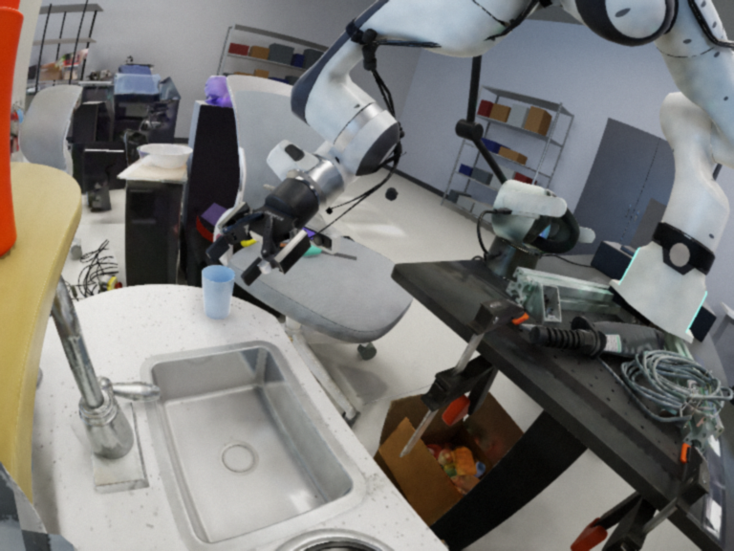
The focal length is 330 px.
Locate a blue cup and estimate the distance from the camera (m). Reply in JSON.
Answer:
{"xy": [220, 307], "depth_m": 0.432}

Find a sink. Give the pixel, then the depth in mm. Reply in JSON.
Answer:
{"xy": [238, 489], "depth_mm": 299}

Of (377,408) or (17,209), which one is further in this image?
(377,408)

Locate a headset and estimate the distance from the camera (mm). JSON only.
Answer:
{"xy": [522, 215], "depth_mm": 434}

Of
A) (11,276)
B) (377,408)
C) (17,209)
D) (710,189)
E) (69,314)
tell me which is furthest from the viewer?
(377,408)

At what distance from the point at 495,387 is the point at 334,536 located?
1303mm

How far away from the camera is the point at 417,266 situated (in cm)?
44.8

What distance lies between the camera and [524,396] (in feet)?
4.372

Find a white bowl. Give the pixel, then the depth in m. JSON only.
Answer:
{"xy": [170, 157], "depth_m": 0.929}

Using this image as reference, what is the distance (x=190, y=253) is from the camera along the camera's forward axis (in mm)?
1039

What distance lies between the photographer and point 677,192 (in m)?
0.343

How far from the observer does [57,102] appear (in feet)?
3.262

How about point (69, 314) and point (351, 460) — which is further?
point (351, 460)

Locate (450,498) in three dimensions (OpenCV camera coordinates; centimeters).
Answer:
(17.0, 45.4, 55.9)

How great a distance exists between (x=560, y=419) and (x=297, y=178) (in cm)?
46.0

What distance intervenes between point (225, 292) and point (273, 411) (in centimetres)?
17.4

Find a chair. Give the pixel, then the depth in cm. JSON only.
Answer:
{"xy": [45, 110], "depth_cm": 98.5}

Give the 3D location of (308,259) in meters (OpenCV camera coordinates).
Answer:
(-0.165, -0.044, 0.928)

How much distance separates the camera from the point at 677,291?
13.41 inches

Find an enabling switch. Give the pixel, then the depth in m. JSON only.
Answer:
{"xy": [644, 339], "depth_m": 0.320}

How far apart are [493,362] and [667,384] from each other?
0.206 m

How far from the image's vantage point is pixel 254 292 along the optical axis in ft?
2.456

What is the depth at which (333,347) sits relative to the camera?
1.320 metres
